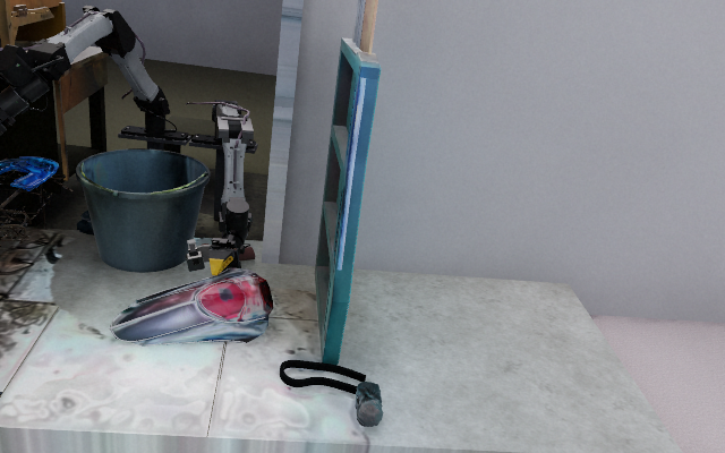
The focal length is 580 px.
1. What's the additional depth of the dark round bucket at (141, 197) compared with the teal door at (346, 181)? (in cm)
27 centimeters, approximately.
2. Estimate the distance between the camera and the black strap at (329, 383). (in cm)
Depth: 127 centimeters.
3. Of the spot at pixel (327, 353) and the spot at pixel (279, 214), which one is farther from the camera?
It's the spot at pixel (279, 214).
4. Depth to the spot at pixel (469, 5), please. (in cm)
Its depth is about 149 centimeters.
5. Q: distance between the dark round bucket at (141, 197) and the black strap at (329, 383)? (in cm)
65 centimeters or so.
6. Which is closest to the camera between the spot at pixel (547, 223) and the spot at pixel (283, 97)?
Should be the spot at pixel (283, 97).
7. Estimate the distance that separates the spot at pixel (102, 256) and the teal door at (346, 181). (in cm)
About 82 centimeters apart.
